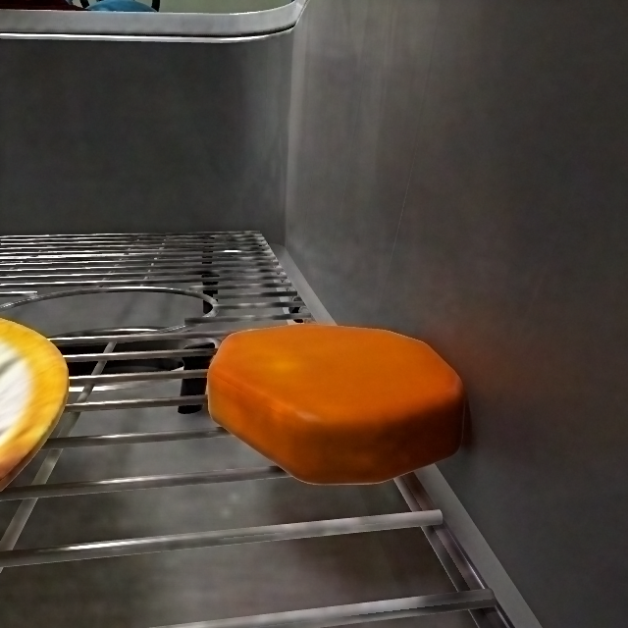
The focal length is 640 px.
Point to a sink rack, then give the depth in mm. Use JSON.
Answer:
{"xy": [448, 545], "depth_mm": 133}

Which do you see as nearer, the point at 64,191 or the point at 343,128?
the point at 343,128

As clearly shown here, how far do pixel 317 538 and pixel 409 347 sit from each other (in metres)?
0.061

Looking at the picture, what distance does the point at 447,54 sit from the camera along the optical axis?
7.36 inches

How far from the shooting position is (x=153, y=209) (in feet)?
2.214

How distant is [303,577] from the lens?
16.3cm

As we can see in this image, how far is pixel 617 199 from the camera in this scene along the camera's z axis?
0.100m

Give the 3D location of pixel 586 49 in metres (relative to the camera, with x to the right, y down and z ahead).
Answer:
(0.047, -0.046, 0.110)

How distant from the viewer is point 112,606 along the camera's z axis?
0.154 metres

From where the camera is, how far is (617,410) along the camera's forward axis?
0.099 meters

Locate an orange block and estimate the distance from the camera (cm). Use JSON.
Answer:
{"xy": [334, 422], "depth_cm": 14.3}

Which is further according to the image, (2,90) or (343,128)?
(2,90)

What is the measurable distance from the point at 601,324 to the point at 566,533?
38mm

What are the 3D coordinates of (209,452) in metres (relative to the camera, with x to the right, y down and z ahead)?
(-0.038, 0.051, 0.233)

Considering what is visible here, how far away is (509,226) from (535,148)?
0.059 feet

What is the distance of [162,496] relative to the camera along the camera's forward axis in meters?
0.204

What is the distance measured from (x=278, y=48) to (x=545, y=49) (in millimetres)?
549

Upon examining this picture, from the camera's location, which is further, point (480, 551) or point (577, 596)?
point (480, 551)

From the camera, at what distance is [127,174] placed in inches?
26.13
